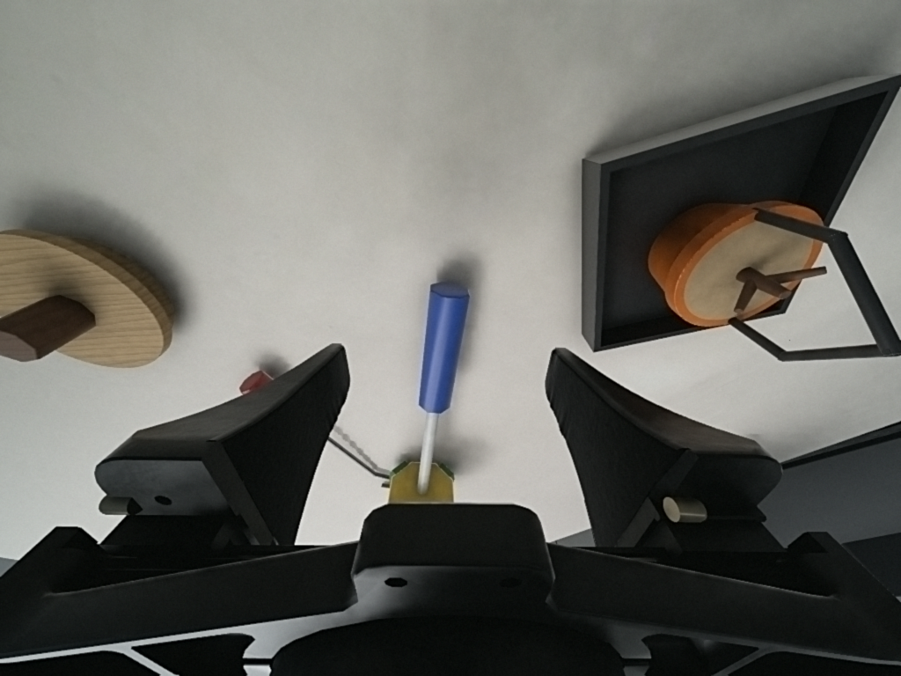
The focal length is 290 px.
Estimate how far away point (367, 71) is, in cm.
11.4
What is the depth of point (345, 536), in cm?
40.2
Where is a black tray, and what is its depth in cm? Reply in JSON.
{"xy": [628, 210], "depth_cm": 14.1}
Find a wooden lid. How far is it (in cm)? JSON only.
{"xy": [80, 295], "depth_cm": 14.7}
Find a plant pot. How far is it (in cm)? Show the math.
Pixel: (736, 278)
Endpoints: (770, 200), (777, 359)
Size in the image = sqrt((777 - 770)^2 + (359 - 200)^2) = 159 px
Actual size ≈ 6.4 cm
Distance from the camera = focal length * actual size / size in the image = 290 * 6.4 / 159 = 11.7 cm
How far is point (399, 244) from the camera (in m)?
0.155
